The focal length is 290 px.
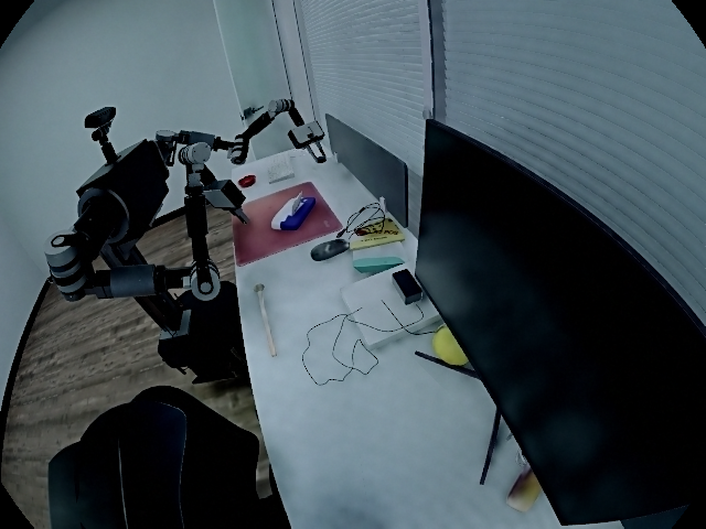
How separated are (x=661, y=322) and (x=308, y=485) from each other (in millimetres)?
600

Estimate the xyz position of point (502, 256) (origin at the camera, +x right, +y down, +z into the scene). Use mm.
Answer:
(196, -11, 338)

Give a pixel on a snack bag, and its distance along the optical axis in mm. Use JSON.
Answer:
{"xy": [395, 236], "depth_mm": 902}

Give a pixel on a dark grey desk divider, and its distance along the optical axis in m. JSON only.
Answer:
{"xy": [388, 187], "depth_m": 0.937}

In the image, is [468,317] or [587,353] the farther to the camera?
[468,317]

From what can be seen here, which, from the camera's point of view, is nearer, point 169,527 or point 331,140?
point 169,527

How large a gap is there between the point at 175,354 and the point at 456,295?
4.369 feet

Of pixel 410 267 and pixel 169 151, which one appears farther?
pixel 169 151

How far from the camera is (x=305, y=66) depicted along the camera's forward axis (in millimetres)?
1418

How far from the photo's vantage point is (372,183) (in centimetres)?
107.3

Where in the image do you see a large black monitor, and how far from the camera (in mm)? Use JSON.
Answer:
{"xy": [571, 351], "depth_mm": 241}

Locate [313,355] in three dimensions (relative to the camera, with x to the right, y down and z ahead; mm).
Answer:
(-94, 219, 660)

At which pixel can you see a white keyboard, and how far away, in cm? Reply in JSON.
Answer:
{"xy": [282, 169], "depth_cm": 141.1}

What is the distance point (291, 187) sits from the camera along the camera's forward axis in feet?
4.203

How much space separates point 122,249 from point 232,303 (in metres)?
0.644

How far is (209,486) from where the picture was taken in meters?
0.378

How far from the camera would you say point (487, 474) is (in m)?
0.406

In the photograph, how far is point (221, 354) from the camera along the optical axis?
1.171m

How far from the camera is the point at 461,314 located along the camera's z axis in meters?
0.484

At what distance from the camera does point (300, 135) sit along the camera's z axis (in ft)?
3.675

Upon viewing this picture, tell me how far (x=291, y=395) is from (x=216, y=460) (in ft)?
0.752
